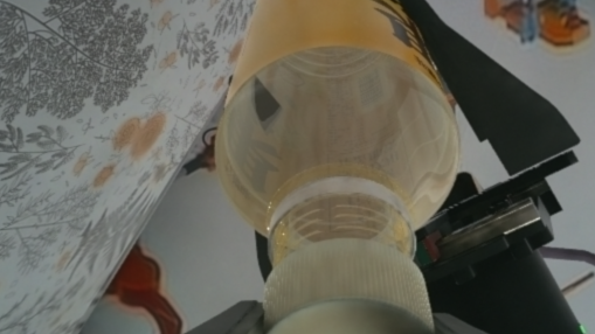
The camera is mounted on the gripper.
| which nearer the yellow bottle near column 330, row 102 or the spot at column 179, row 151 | the yellow bottle near column 330, row 102 |
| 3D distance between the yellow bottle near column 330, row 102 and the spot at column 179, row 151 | 46 centimeters |
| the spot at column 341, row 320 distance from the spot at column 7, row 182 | 29 centimeters |
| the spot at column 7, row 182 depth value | 31 centimeters |
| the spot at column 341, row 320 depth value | 8 centimeters |
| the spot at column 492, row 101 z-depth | 15 centimeters |
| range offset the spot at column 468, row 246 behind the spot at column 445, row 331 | 8 centimeters |
